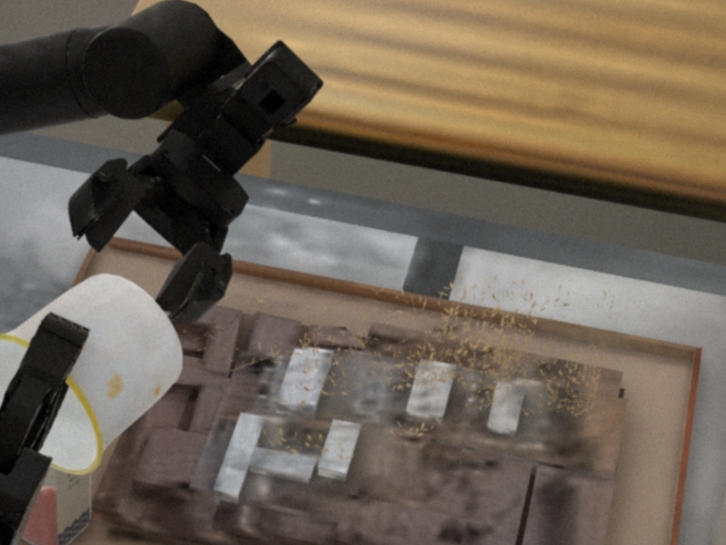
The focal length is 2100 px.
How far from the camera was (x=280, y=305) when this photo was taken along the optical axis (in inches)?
80.82

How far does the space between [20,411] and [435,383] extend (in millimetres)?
819

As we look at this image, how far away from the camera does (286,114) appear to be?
1596 mm

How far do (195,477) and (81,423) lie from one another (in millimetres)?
514

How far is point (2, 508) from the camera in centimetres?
110.6

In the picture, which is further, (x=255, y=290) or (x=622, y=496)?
(x=255, y=290)

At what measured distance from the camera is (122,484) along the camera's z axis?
1841 millimetres

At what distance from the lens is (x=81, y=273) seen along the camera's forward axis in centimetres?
206.0

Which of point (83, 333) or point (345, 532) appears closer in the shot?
point (83, 333)

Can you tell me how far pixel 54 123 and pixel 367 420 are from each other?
0.400m

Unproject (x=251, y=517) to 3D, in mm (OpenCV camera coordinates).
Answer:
(-96, 211, 1806)

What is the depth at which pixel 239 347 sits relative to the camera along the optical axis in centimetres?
197.8

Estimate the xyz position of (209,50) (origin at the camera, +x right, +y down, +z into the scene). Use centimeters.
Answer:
(-12.6, -18.2, 172.6)

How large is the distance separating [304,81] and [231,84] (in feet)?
0.431

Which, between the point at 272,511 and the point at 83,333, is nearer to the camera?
the point at 83,333

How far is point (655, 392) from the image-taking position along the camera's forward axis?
6.549ft

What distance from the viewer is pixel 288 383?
1902mm

